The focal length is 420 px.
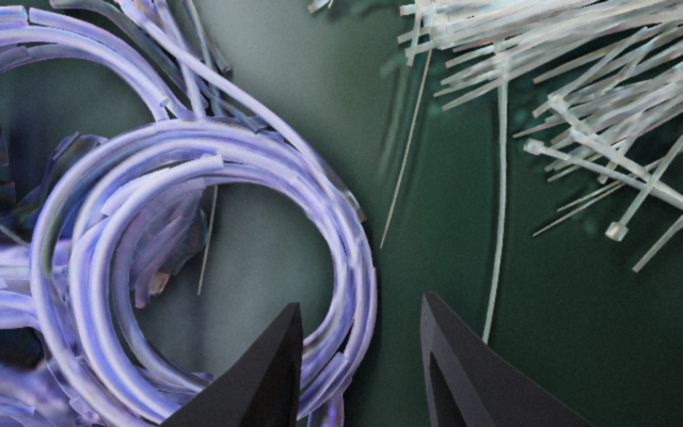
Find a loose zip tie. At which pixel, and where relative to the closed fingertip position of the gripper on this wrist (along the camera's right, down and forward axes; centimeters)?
(497, 247), offset (4.1, -1.7, 1.2)

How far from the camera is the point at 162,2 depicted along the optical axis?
123mm

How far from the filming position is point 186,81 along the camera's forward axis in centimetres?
12.2

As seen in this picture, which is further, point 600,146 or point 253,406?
point 600,146

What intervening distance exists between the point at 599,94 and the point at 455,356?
95mm

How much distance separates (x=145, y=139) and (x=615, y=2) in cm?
13.4

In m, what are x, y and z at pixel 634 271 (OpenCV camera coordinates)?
(0.085, 0.017, 0.120)

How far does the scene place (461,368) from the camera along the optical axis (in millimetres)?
71

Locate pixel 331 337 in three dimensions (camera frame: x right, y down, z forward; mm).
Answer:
(-3, 35, 116)

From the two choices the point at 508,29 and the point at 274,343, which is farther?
the point at 508,29

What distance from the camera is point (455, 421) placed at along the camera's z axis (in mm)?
91

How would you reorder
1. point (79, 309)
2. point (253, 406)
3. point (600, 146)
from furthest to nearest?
point (600, 146), point (79, 309), point (253, 406)

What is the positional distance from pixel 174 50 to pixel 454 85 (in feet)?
0.266

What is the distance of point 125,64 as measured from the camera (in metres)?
0.113

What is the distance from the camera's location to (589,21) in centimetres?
11.9

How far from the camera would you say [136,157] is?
0.339ft

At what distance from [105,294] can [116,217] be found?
0.74 inches

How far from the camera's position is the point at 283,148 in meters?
0.119
